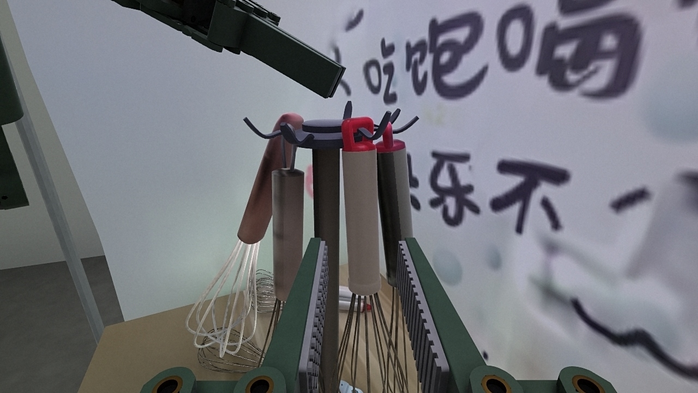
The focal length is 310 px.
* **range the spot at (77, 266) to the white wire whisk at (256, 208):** 0.662 meters.
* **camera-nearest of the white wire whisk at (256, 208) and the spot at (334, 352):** The white wire whisk at (256, 208).
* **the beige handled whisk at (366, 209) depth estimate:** 0.188 meters.
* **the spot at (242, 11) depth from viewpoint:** 0.210 meters.
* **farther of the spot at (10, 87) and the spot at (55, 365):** The spot at (55, 365).
